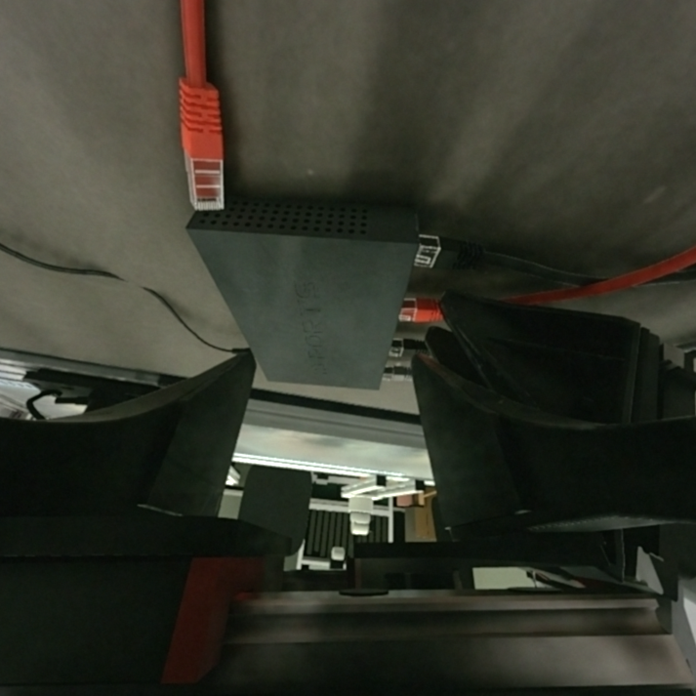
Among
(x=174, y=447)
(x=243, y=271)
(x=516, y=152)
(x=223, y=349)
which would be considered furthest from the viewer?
(x=223, y=349)

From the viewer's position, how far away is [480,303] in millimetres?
153

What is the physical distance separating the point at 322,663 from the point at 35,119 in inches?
7.55

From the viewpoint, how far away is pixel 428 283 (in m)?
0.17

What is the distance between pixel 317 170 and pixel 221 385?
0.10 m

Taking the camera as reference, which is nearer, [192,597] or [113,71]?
[192,597]

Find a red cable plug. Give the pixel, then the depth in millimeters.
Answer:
[196,117], 95 millimeters

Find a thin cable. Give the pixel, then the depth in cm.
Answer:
(17, 256), 16.4 cm

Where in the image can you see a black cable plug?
(436,252)

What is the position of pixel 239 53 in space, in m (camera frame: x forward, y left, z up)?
(0.089, 0.035, 0.097)

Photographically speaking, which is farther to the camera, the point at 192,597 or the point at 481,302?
the point at 481,302

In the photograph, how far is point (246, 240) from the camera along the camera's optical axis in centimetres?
12.2

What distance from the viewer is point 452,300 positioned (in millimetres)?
156

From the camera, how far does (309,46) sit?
86 millimetres

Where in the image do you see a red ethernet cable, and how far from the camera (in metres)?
(598, 288), 0.140 metres

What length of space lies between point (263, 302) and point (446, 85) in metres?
0.12

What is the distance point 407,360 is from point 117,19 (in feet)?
0.79

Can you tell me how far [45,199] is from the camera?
142 millimetres

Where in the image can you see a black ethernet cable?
(511, 262)

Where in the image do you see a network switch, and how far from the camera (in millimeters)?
(339,307), 156 millimeters

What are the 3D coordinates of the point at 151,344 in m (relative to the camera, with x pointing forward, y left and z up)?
(0.270, 0.186, 0.006)

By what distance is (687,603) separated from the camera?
505 millimetres

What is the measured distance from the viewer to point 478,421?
0.08 metres
